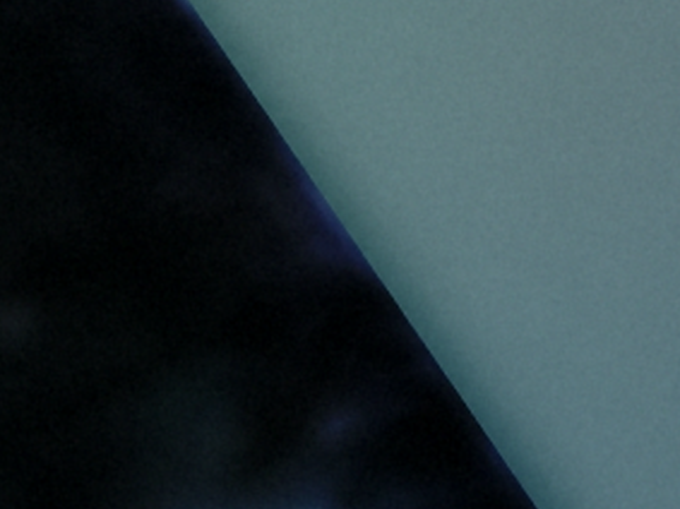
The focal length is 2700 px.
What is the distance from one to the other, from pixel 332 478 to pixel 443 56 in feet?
0.260

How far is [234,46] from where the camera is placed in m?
0.423

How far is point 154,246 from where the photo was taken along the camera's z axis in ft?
1.291

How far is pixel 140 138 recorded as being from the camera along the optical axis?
0.402 m

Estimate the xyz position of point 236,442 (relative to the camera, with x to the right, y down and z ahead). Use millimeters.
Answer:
(-14, 26, 380)

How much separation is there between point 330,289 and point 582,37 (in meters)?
0.066

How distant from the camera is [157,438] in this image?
0.379m

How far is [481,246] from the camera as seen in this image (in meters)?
0.408

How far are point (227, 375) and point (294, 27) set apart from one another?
67 millimetres

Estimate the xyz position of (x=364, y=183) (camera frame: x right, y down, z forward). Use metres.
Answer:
(0.004, -0.011, 0.412)

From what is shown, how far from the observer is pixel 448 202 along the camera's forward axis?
0.412 m

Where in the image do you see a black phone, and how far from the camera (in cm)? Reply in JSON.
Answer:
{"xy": [106, 277], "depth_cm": 39.1}

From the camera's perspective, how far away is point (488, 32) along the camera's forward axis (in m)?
0.427

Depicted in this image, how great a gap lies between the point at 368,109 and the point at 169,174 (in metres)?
0.037

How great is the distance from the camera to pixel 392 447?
0.381 metres
